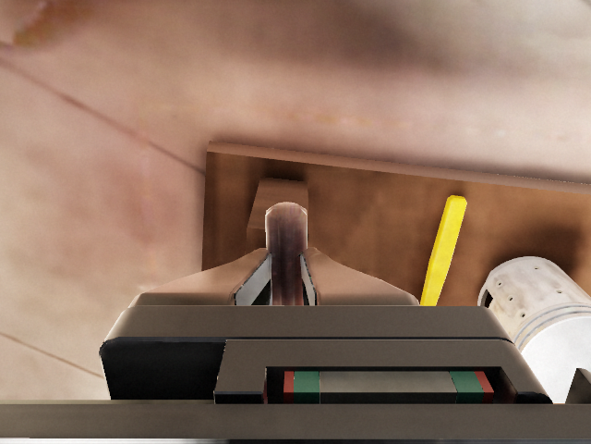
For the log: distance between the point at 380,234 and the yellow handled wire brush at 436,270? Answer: about 38 millimeters
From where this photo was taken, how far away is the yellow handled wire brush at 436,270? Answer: about 251 millimeters
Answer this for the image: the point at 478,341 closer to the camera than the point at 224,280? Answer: yep
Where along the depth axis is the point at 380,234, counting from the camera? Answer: about 249 millimeters
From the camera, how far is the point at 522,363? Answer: about 64 millimeters
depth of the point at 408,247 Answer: about 252 millimeters
